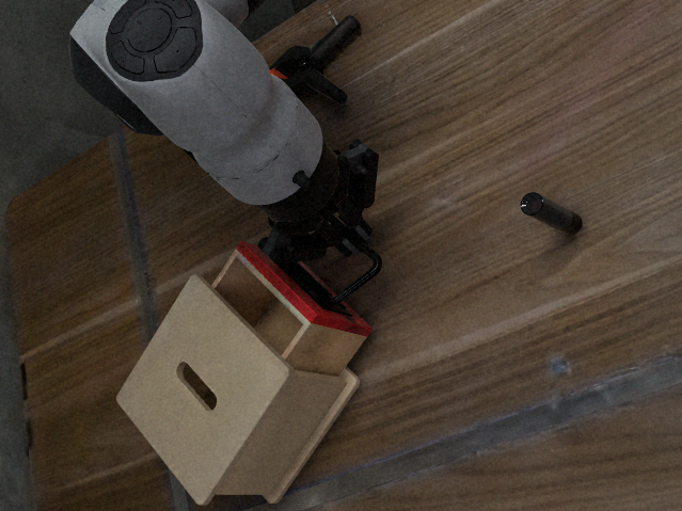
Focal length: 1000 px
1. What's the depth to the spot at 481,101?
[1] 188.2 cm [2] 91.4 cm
2
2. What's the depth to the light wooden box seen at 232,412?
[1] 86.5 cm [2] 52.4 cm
1
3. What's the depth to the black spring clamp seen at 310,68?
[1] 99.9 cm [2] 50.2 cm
1
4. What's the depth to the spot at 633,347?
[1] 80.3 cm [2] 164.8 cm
1
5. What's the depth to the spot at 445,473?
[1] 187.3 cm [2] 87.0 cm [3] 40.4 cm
2
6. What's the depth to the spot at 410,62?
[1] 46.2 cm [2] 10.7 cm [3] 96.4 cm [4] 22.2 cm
3
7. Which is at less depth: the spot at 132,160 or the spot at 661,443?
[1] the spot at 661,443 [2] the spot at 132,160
1
